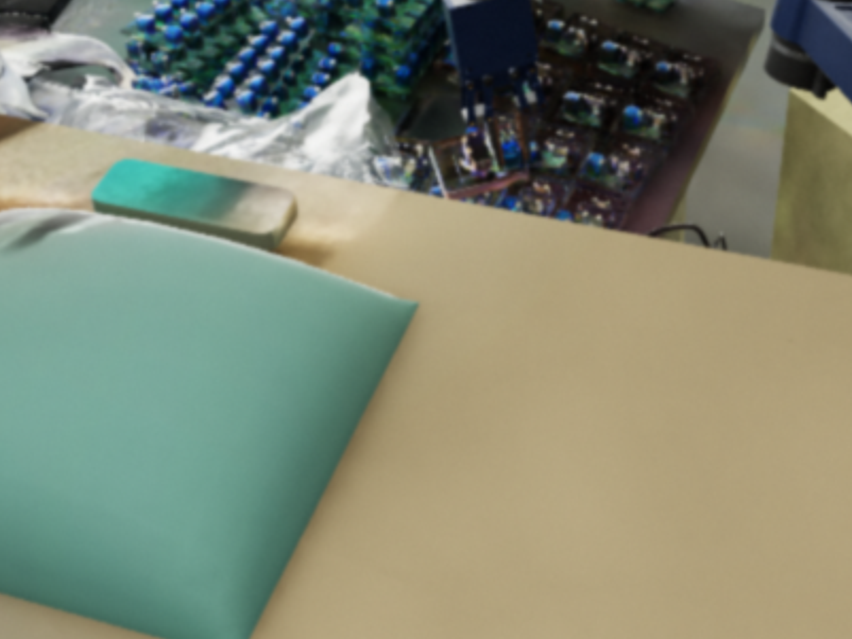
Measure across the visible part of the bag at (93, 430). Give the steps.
Physical size ≈ 25.7 cm
Edge pixels: (44, 605), (152, 223)
Size in the image = √((152 - 44)² + (605 - 223)²) = 397 px
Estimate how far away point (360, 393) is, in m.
1.006
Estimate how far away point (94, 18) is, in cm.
208.2
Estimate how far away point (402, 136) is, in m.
1.863
